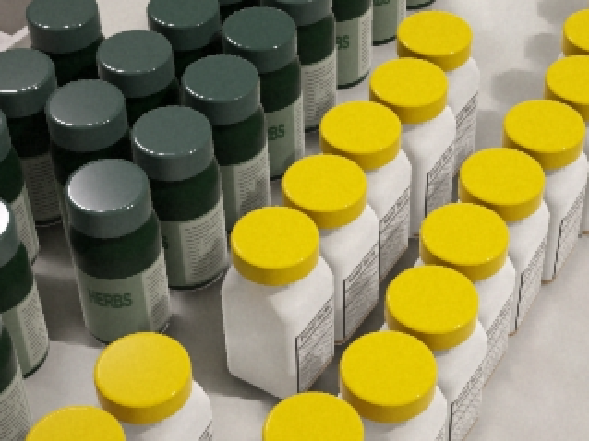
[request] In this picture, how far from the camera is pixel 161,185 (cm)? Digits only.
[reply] 74
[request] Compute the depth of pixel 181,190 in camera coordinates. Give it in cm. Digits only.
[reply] 74
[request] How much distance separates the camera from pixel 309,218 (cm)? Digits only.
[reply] 70
